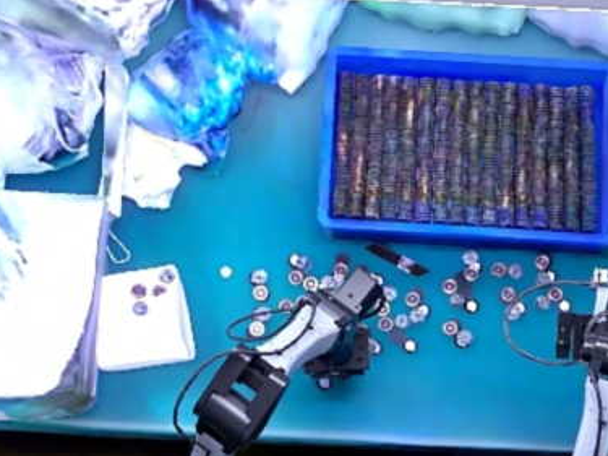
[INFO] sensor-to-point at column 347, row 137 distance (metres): 4.58
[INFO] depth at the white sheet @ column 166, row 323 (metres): 4.50
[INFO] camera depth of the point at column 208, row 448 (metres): 4.11
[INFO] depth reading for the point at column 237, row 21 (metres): 4.64
